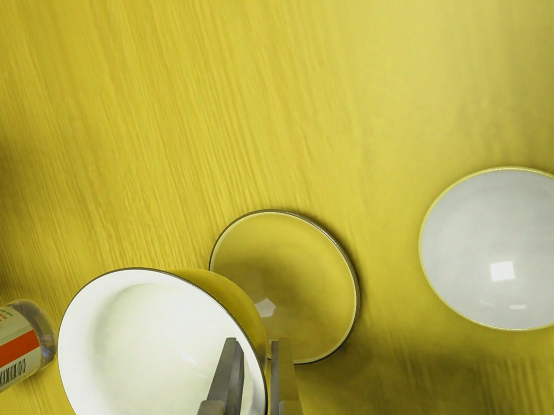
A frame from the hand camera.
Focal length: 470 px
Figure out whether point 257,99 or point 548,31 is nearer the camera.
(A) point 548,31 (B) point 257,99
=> A
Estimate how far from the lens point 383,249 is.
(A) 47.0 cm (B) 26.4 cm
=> B
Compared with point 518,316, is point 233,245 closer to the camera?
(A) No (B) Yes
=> A
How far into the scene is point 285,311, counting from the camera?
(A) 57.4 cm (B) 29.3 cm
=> B
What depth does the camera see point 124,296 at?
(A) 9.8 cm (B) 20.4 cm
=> B
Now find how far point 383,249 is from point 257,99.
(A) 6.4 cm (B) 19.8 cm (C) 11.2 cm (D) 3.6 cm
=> C
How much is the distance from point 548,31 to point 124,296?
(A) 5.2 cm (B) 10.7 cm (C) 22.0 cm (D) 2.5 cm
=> C
